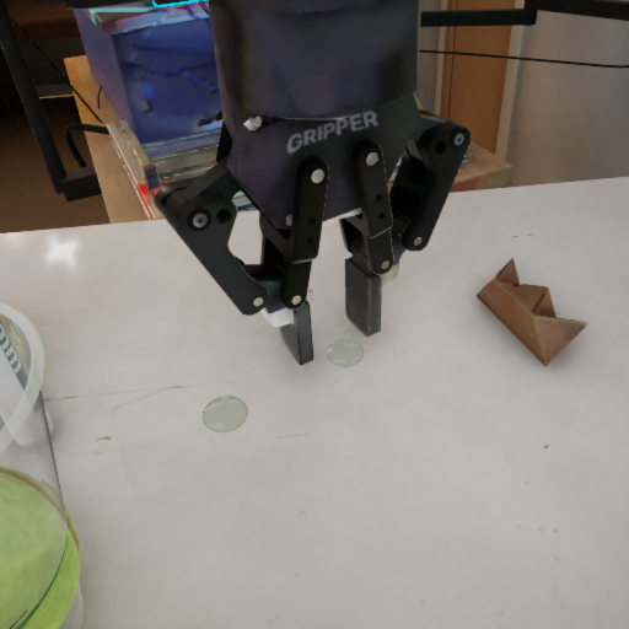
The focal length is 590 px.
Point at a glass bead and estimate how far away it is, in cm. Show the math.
Location: (342, 348)
Endpoints: (326, 353), (363, 353)
Size in the image = 363 - 326 = 37 px
True size ≈ 1.8 cm
Distance = focal length × true size / size in the image = 590 × 1.8 / 37 = 28.7 cm
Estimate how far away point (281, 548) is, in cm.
22.1
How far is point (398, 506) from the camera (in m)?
0.232
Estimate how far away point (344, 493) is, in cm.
23.9
